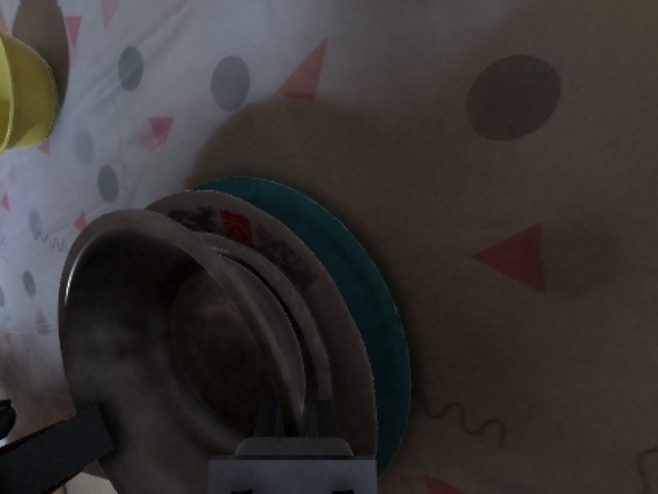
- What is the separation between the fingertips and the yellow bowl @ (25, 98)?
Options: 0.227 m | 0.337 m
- 0.337 m
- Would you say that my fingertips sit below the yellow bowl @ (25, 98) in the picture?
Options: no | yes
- yes
